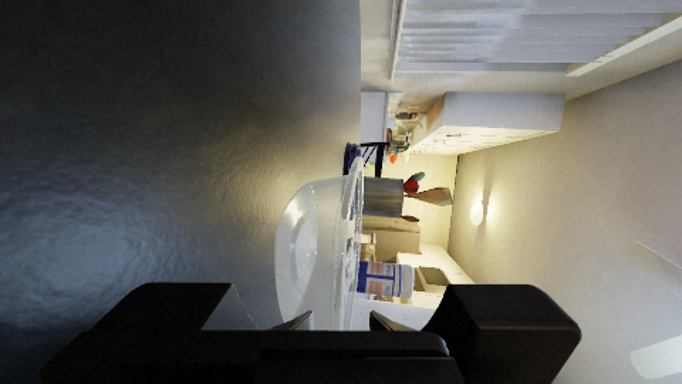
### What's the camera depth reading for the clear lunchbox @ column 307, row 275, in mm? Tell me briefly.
Close to 160 mm.

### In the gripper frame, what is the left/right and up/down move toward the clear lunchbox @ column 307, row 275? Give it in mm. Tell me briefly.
Go 24 mm left and 16 mm up.

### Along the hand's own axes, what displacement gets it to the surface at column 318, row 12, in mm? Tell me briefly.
Roughly 23 mm left, 202 mm up and 195 mm forward.

